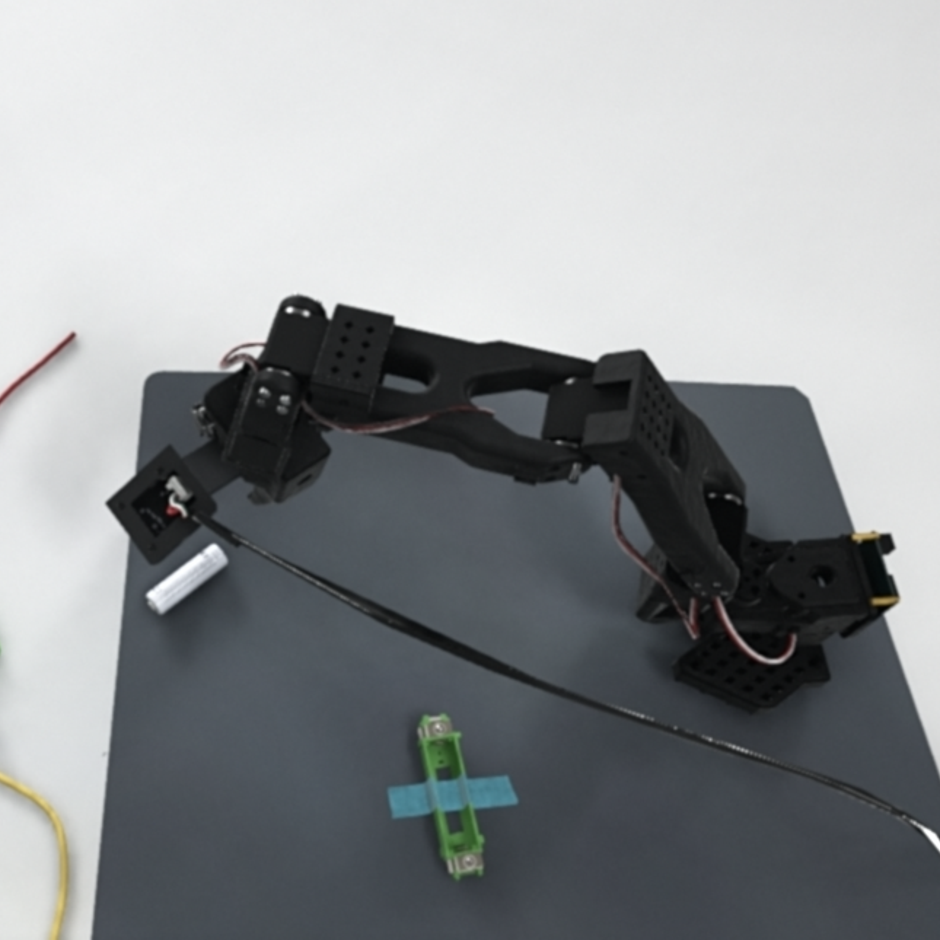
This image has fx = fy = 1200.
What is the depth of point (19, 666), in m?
0.678
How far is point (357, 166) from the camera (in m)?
0.876
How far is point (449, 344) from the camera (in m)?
0.556
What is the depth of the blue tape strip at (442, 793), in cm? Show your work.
Real size ≈ 6.8 cm
Edges: (389, 800), (511, 786)
Apparent size = sqrt((511 - 389)^2 + (800 - 786)^2) = 123 px
Depth = focal length * real size / apparent size = 1200 * 6.8 / 123 = 66.3 cm
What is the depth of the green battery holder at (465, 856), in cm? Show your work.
Real size ≈ 2.3 cm
Edges: (440, 844), (482, 837)
Apparent size = sqrt((482 - 440)^2 + (844 - 837)^2) = 43 px
Depth = focal length * real size / apparent size = 1200 * 2.3 / 43 = 64.2 cm
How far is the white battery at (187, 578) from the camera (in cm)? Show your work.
Real size ≈ 5.1 cm
Edges: (150, 607), (222, 552)
Apparent size = sqrt((222 - 150)^2 + (607 - 552)^2) = 91 px
Depth = focal length * real size / apparent size = 1200 * 5.1 / 91 = 67.3 cm
